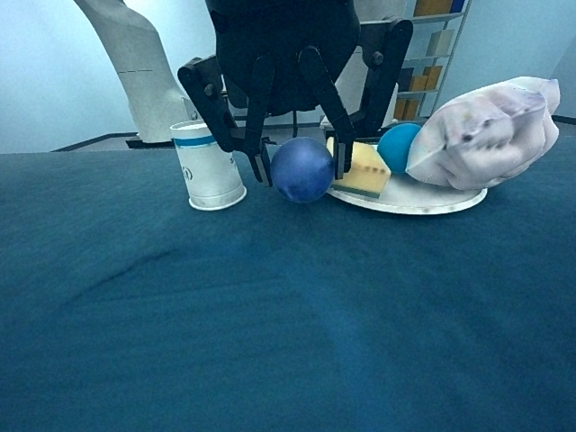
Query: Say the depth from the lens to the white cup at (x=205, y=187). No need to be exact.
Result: 9 inches
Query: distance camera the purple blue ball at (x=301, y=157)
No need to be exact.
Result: 6 inches
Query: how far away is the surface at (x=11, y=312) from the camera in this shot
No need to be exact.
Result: 5 inches
